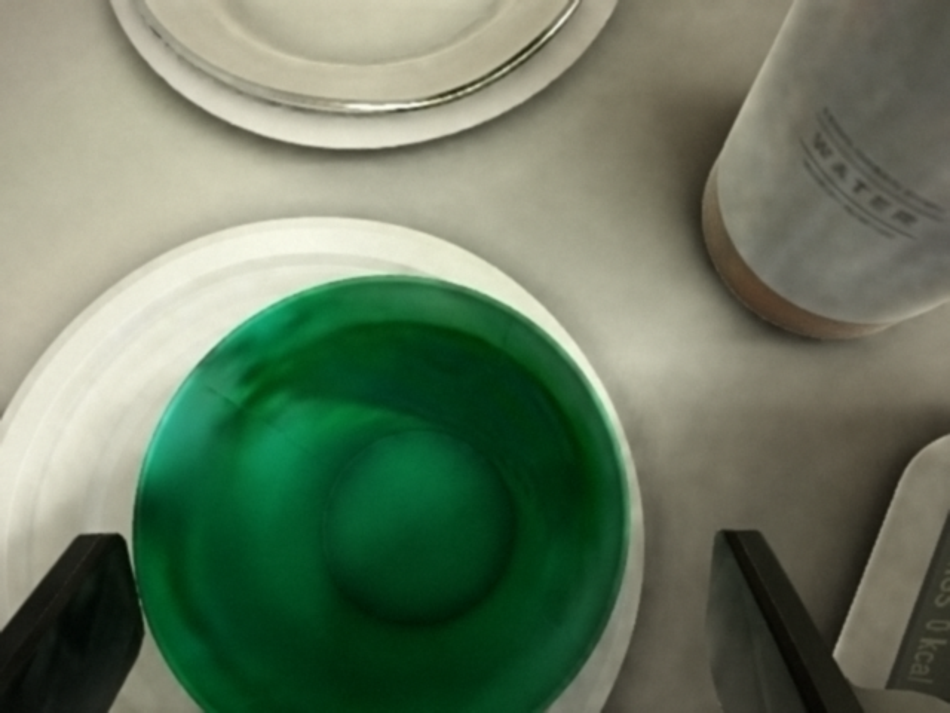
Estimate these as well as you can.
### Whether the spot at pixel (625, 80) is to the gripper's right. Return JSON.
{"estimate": true}

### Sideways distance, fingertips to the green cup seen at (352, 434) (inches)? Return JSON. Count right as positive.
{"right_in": -0.9}

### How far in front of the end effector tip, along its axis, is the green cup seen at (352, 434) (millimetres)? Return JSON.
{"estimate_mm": 64}

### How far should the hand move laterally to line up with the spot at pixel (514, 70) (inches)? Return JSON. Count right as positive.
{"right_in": 0.8}

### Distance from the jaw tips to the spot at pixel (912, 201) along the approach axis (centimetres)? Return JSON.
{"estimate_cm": 4.1}

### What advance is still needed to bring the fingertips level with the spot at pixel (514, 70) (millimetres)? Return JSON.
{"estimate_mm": 145}

